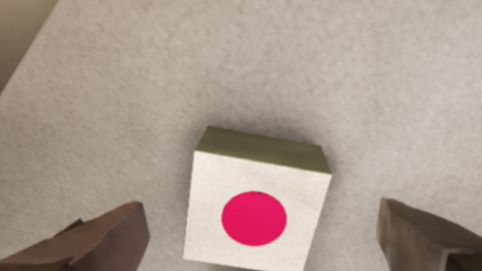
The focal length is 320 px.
Give me the side offset to the point at (338, 186), measured from the fingertips.
Options: right: 26 millimetres | left: 26 millimetres
Answer:
right: 26 millimetres
For alignment with the point at (296, 50), is a rightward move of the end effector required?
Options: No | Yes
Answer:
Yes
Camera-to-point at (338, 186) range?
Options: 221 millimetres | 110 millimetres | 443 millimetres
Answer:
110 millimetres
